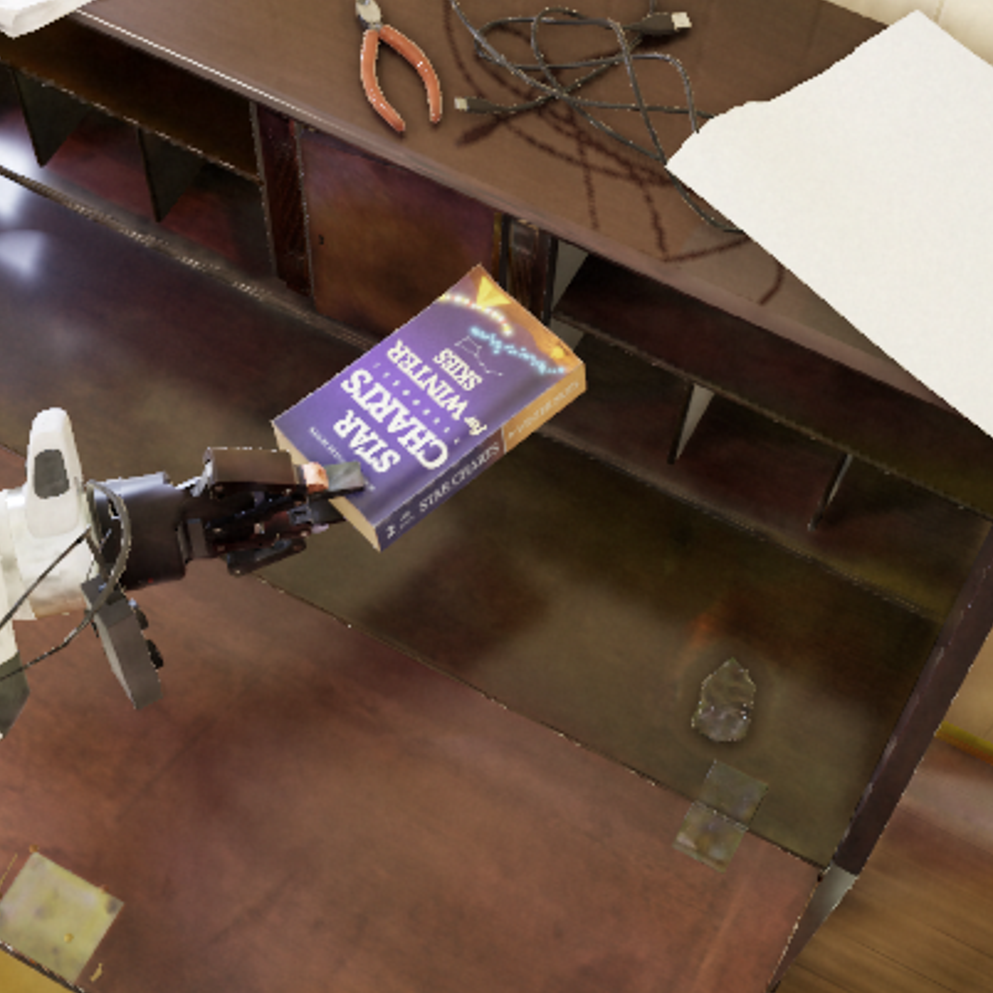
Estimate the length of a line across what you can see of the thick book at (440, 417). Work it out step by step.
Actual span ≈ 11.6 cm
Endpoints: (380, 341), (483, 471)
Span in pixels = √((483 − 380)² + (471 − 341)²) = 166 px
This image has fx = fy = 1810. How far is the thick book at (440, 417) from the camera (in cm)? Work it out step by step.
Depth = focal length × actual span ÷ span in pixels = 1810 × 11.6 ÷ 166 = 126.5 cm
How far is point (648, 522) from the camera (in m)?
1.416
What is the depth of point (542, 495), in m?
1.427
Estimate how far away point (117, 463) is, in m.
1.444
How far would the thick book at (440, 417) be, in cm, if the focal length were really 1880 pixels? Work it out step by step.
Depth = focal length × actual span ÷ span in pixels = 1880 × 11.6 ÷ 166 = 131.4 cm
